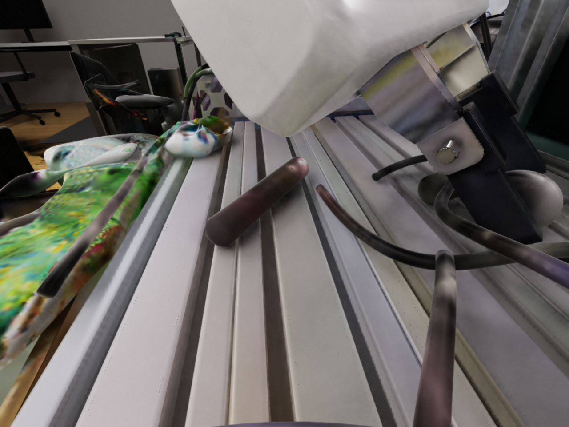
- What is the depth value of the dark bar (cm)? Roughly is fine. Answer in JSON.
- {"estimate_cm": 14}
